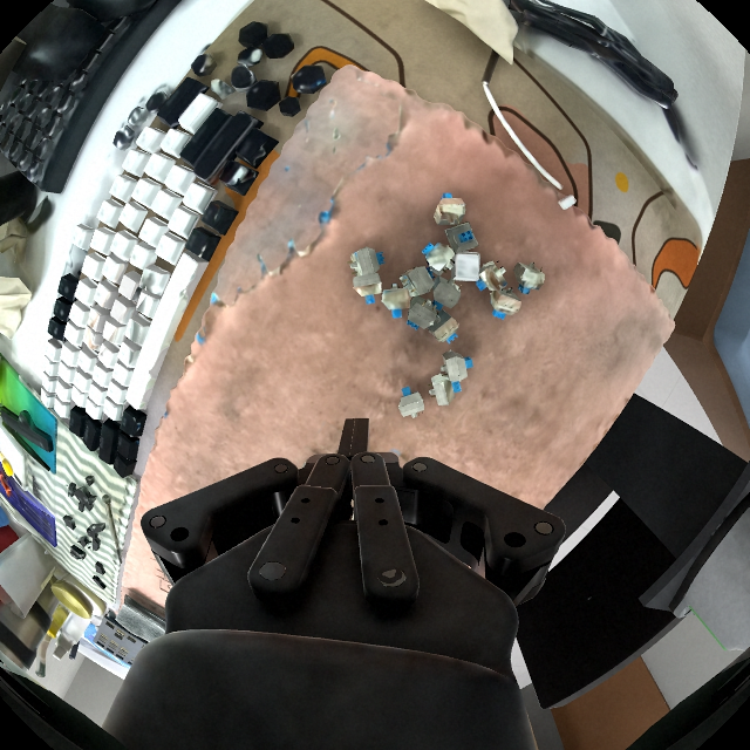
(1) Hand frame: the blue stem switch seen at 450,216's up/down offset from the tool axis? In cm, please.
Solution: up 10.9
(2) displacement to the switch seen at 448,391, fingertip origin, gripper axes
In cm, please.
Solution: right 4.9 / up 1.4 / forward 2.7
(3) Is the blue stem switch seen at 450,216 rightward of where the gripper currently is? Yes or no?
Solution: yes
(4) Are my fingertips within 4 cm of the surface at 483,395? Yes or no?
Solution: no
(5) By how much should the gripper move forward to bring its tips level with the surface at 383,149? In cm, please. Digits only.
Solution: 3.9
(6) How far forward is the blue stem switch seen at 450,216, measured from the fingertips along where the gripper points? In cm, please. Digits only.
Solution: 2.7
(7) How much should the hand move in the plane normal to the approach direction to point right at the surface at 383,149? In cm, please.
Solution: right 1.3 / up 15.0
